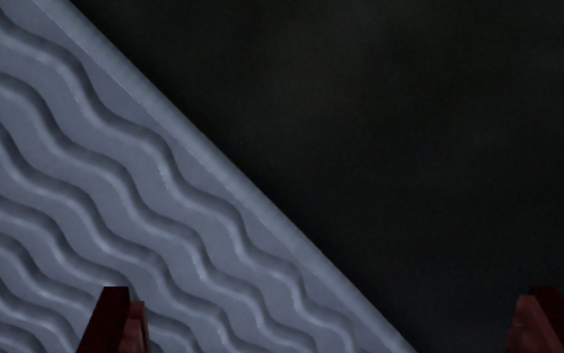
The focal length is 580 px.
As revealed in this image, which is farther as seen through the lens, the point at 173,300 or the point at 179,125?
the point at 173,300

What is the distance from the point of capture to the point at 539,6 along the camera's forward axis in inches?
4.42

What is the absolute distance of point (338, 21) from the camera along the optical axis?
0.371 ft

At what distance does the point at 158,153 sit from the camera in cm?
12.3

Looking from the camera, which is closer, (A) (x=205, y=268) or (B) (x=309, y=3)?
(B) (x=309, y=3)

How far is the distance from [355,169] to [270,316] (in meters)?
0.052

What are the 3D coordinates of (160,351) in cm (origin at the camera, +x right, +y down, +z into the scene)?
(-3.5, 5.0, 16.7)

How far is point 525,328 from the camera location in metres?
0.092

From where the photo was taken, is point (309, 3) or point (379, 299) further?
point (379, 299)

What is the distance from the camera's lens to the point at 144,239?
0.143 metres

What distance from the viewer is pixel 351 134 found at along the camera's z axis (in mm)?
128

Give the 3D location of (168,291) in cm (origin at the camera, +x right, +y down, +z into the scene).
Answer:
(-2.9, 2.9, 14.9)

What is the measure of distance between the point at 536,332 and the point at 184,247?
8.0 cm

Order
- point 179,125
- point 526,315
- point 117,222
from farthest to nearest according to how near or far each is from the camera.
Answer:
1. point 117,222
2. point 179,125
3. point 526,315

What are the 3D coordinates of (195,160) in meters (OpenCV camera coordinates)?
(-0.019, -0.004, 0.129)

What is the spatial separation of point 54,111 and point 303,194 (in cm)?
5.9

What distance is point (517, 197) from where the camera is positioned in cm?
14.0

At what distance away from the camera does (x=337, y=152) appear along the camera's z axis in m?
0.131

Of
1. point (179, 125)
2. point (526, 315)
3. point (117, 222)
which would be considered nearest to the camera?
point (526, 315)

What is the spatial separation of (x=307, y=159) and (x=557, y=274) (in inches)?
3.02

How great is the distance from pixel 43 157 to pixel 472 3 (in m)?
0.096

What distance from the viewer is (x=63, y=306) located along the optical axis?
157mm
